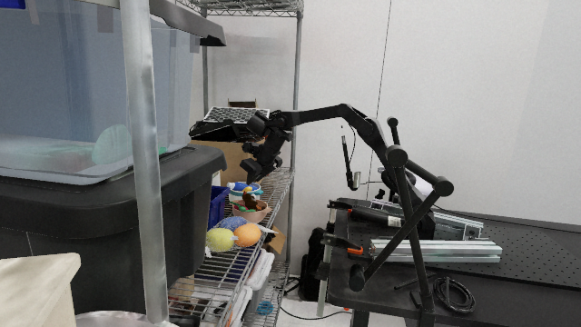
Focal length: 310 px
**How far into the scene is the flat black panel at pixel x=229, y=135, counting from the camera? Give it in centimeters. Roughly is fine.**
127 centimeters

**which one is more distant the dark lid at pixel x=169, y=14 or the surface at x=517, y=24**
the surface at x=517, y=24

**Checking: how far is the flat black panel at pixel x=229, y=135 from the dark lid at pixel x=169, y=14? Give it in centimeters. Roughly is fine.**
81 centimeters

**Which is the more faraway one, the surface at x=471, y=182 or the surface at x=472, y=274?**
the surface at x=471, y=182

